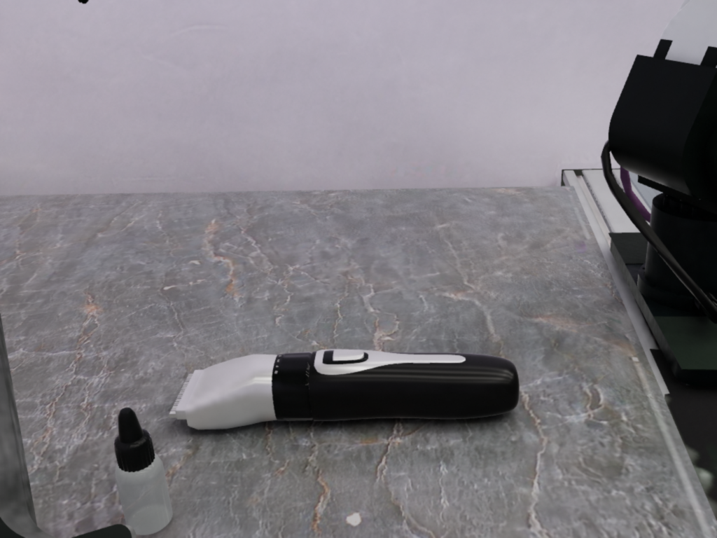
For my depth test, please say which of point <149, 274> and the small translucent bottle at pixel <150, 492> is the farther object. Point <149, 274>
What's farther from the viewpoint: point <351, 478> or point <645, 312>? Point <645, 312>
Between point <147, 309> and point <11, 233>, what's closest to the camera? Point <147, 309>
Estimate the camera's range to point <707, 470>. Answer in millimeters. 334 mm
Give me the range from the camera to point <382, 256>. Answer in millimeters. 582 mm
